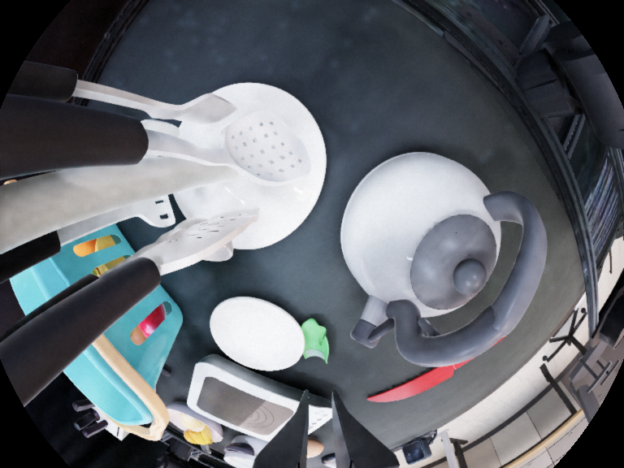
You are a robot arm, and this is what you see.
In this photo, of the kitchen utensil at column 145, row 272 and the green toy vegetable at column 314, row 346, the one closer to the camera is the kitchen utensil.
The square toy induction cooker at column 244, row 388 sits 207 millimetres from the camera.
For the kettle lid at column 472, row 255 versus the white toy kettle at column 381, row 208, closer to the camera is the kettle lid.
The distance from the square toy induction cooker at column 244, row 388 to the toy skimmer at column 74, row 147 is 265 millimetres.
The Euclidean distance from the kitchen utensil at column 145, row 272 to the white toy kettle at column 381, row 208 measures 115 millimetres.
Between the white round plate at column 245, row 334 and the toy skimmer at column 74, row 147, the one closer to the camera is the toy skimmer.
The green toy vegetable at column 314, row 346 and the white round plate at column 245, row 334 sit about 72 millimetres from each other.
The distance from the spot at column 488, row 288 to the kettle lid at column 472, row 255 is 144 millimetres.
